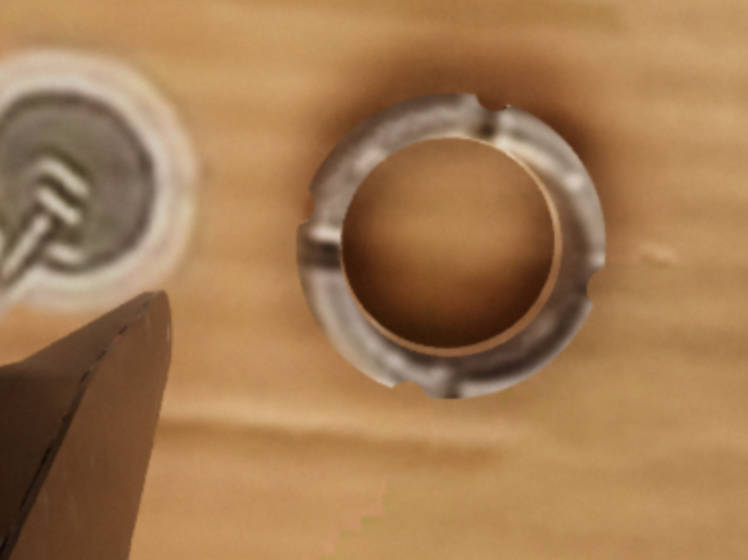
<question>the notched metal ring how wide
[cm]</question>
<answer>3.6</answer>
<question>Distance of the notched metal ring from the lens? [cm]</question>
<answer>15.5</answer>
